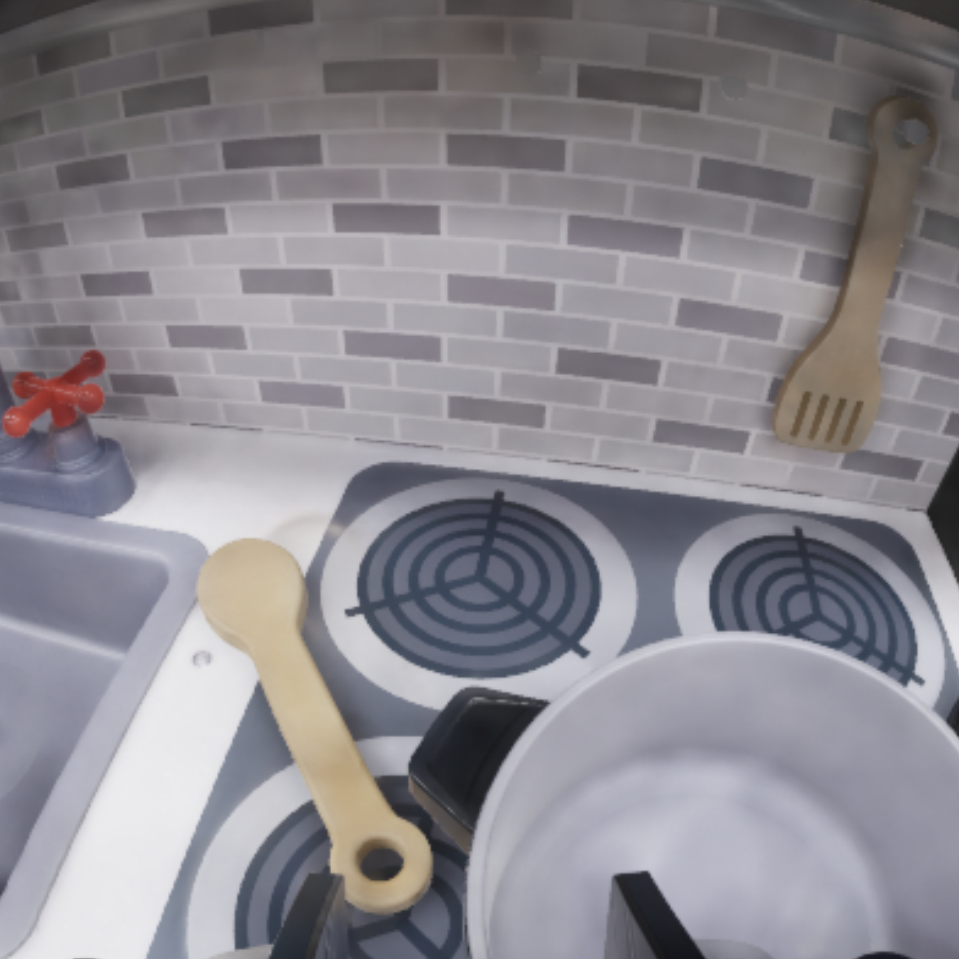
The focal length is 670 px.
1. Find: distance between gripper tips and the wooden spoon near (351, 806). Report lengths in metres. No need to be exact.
0.07 m
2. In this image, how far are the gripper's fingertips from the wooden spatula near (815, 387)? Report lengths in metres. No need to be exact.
0.23 m
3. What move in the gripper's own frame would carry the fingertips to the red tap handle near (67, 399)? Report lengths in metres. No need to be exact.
left: 0.16 m, up: 0.14 m, forward: 0.11 m
